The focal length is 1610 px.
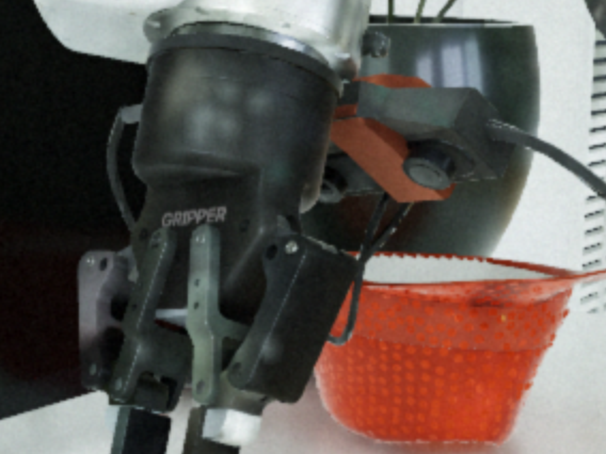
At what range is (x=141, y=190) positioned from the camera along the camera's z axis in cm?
91.1

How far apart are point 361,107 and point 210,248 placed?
0.306 feet

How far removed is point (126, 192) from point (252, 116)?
1.028 feet

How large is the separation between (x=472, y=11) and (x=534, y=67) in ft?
2.087

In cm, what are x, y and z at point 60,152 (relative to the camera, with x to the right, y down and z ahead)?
(-12.7, -3.9, 85.3)

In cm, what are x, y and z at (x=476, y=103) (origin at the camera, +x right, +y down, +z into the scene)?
(7.0, -5.0, 64.7)

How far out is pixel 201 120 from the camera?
59.7 centimetres

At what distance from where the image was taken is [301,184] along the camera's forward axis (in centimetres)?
60.7

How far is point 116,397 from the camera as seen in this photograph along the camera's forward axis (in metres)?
0.618

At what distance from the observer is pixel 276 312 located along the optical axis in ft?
1.850

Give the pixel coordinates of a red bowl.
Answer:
(457,361)

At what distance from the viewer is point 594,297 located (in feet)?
5.766

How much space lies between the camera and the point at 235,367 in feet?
1.869

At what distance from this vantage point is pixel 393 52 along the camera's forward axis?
1047mm
